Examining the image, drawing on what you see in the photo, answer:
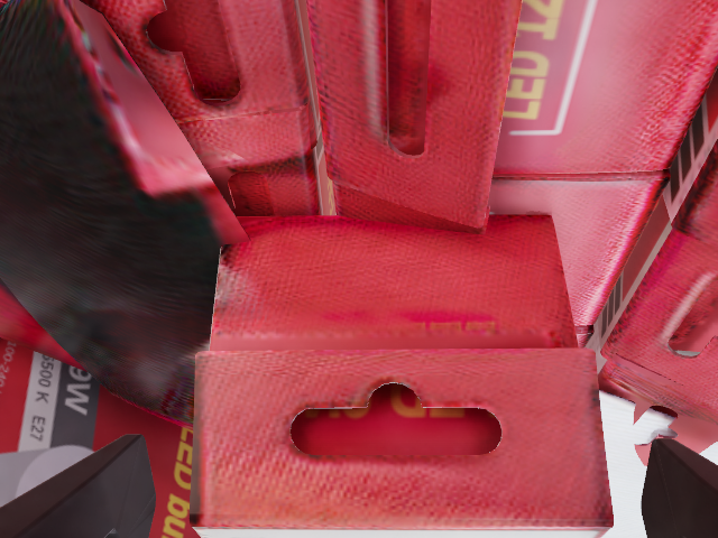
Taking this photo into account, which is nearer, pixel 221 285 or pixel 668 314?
pixel 221 285

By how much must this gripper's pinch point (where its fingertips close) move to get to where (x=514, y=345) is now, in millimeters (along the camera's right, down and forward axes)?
(20, -19, 4)

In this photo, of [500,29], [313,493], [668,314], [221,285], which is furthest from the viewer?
[668,314]

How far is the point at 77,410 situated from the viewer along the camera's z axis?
186mm

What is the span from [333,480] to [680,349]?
0.338ft

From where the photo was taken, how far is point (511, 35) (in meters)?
0.09

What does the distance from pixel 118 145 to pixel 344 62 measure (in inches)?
1.47

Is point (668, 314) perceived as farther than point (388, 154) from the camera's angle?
Yes

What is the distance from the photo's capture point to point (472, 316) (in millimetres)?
123

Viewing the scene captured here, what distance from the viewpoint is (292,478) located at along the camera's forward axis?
108 millimetres

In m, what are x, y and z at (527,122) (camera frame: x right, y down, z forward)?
(0.026, -0.022, 0.114)

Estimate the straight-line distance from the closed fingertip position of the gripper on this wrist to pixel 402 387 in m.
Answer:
0.01

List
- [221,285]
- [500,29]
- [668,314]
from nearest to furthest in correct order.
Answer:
[500,29] → [221,285] → [668,314]

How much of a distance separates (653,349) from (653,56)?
8.2 centimetres

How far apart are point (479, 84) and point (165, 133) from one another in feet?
0.16

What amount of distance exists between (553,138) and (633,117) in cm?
1.2

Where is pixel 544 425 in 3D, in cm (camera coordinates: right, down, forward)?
(2.7, 2.3, 10.8)

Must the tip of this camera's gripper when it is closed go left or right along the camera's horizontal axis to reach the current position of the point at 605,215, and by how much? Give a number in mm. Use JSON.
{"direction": "right", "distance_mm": 39}

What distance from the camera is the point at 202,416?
11.1cm

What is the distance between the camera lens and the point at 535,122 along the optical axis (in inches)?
4.50

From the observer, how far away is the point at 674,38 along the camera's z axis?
101 mm

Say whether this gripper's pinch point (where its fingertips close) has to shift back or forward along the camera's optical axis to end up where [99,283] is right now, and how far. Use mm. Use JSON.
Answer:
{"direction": "forward", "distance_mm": 25}

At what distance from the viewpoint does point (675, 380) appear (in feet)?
0.56

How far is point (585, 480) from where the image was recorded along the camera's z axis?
4.16 inches

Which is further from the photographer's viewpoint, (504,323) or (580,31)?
(504,323)

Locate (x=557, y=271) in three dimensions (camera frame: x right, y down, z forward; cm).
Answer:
(3.4, 0.0, 12.8)

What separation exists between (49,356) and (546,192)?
0.417 ft
